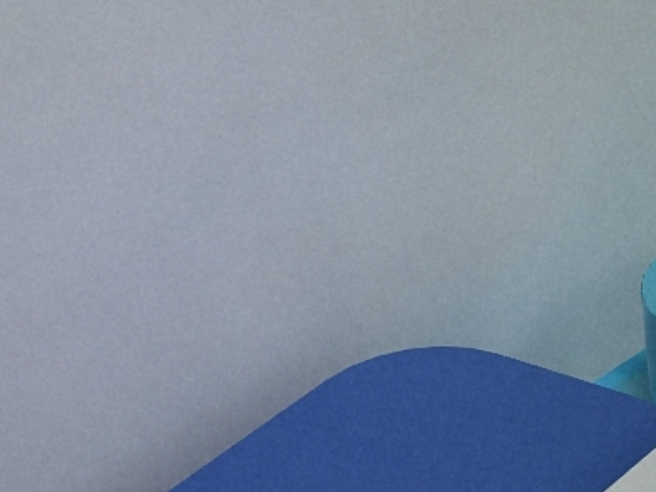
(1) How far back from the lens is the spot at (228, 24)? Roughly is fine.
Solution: It's 58 cm away.
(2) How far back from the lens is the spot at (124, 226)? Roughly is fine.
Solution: It's 57 cm away.
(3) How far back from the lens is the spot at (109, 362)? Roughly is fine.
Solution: It's 58 cm away.
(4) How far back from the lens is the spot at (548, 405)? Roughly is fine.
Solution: It's 58 cm away.
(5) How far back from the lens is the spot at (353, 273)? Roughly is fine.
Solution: It's 65 cm away.
